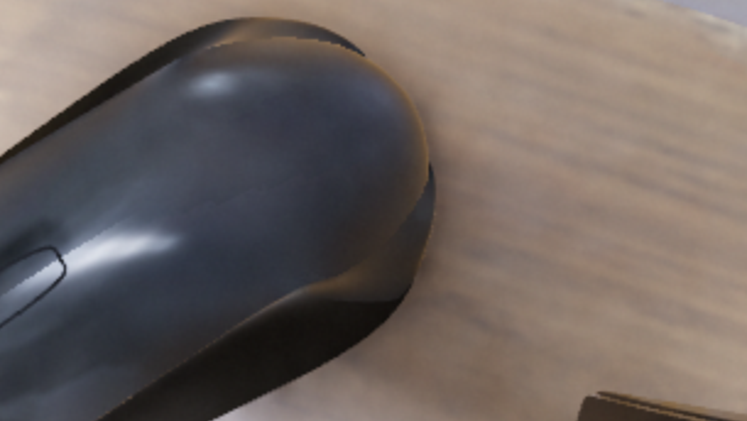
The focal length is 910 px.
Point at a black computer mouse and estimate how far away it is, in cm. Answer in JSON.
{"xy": [101, 275], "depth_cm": 13.9}
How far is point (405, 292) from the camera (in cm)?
17.7
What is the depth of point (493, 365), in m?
0.177
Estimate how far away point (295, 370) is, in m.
0.177
